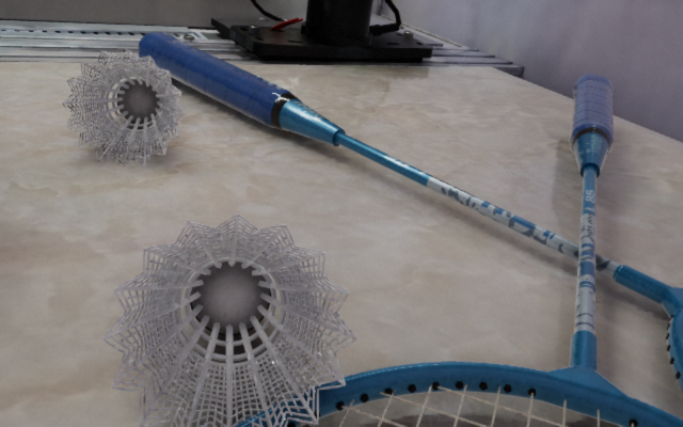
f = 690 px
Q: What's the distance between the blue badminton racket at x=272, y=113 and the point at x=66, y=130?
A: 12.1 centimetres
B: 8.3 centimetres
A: A
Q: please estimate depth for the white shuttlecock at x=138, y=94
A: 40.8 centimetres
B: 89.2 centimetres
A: A
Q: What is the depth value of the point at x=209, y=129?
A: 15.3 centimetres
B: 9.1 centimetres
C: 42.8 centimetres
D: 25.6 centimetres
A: C
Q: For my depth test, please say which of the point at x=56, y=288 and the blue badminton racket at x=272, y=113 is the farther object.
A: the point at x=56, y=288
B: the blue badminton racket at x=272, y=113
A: B
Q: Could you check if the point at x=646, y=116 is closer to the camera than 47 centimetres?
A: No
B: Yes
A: A
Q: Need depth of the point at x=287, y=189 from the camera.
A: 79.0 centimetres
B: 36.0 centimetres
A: B
